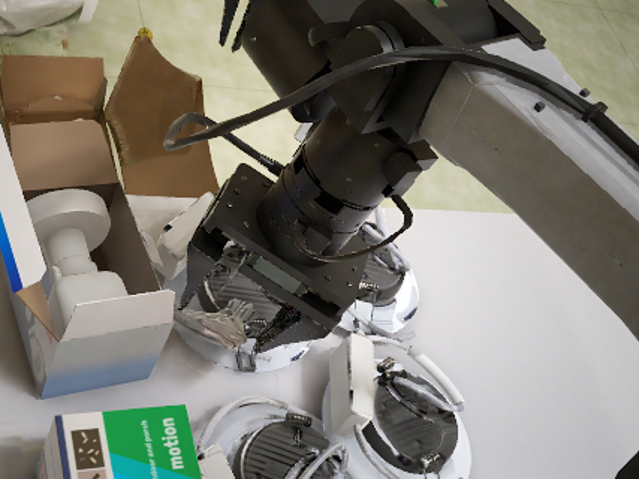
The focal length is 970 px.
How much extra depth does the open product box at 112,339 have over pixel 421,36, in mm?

141 millimeters

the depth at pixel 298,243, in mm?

550 millimeters

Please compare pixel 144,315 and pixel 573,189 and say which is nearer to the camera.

pixel 573,189

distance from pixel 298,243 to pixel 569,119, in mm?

177 millimeters

